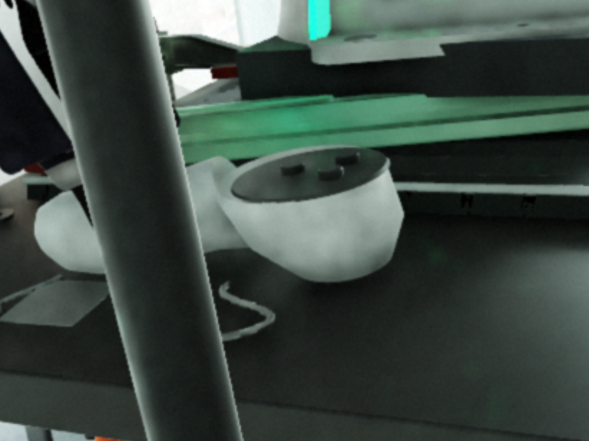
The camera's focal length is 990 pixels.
The hand controller @ (326,218) is at a depth of 35 cm.
The hand controller @ (326,218) and the spot at pixel (444,12) are 19 cm apart.
Between the spot at pixel (3,229) and the spot at pixel (340,192), the greater distance from the camera belongs to the spot at pixel (3,229).
